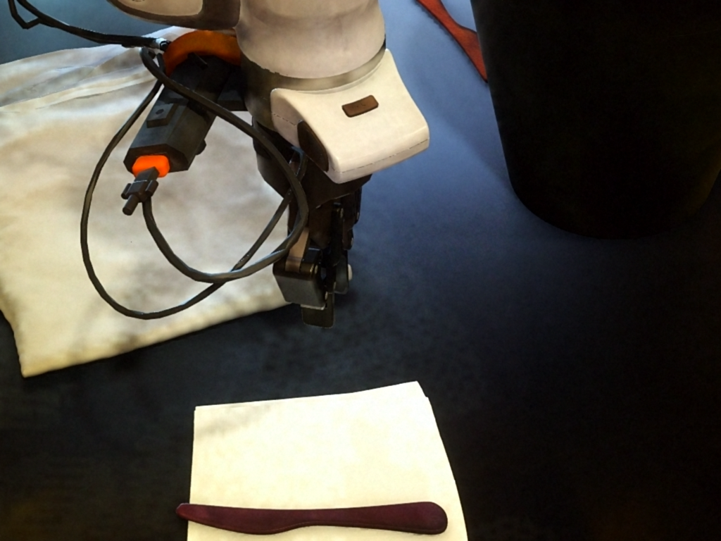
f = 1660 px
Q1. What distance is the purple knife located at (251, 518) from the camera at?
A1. 108.1 centimetres

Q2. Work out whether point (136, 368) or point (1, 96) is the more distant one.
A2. point (1, 96)

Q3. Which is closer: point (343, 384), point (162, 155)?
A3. point (162, 155)

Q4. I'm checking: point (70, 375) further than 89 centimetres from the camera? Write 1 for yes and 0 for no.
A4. 1

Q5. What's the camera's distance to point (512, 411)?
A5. 115.4 centimetres

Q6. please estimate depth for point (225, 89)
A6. 102.6 centimetres

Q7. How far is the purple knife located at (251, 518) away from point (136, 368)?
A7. 17.3 centimetres

